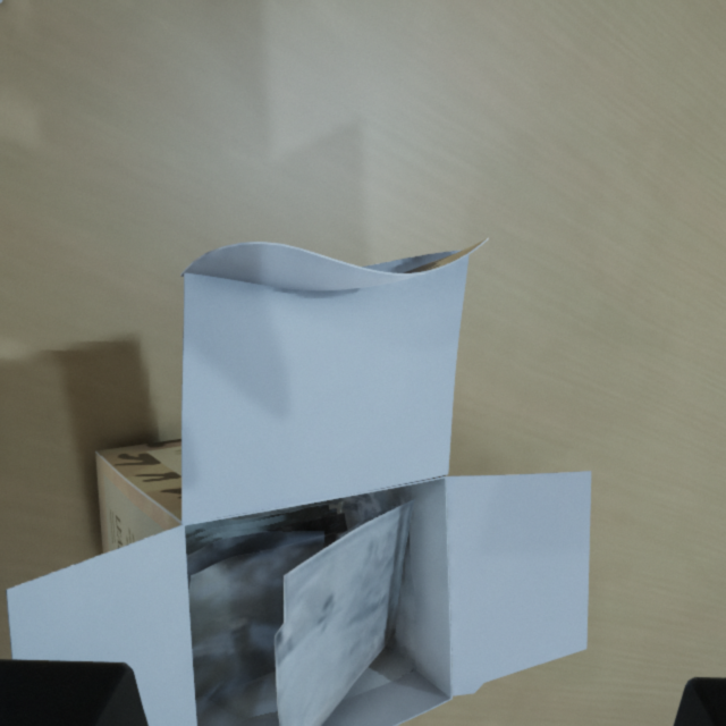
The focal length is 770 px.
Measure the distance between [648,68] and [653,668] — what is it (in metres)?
0.34

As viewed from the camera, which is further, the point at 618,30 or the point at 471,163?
the point at 618,30

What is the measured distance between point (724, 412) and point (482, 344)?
0.624 feet

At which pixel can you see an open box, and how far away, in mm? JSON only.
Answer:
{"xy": [376, 369], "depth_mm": 206}

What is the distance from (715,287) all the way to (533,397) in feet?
0.48

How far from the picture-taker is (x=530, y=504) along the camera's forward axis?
229mm

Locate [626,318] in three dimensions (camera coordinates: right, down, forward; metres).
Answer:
(0.141, -0.024, 0.411)

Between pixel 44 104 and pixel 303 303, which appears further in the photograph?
pixel 44 104

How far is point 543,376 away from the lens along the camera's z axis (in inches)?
15.15

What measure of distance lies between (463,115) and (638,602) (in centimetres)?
28.7

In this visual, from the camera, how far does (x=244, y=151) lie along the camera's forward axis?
0.30m

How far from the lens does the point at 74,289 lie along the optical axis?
0.27 metres

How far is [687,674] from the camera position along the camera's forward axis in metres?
0.47

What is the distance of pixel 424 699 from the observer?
0.24 m

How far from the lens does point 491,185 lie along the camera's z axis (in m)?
0.36

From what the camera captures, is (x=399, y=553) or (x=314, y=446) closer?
(x=314, y=446)

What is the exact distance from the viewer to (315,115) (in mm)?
310

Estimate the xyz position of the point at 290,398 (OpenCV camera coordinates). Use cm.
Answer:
(-1.8, 0.9, 19.4)
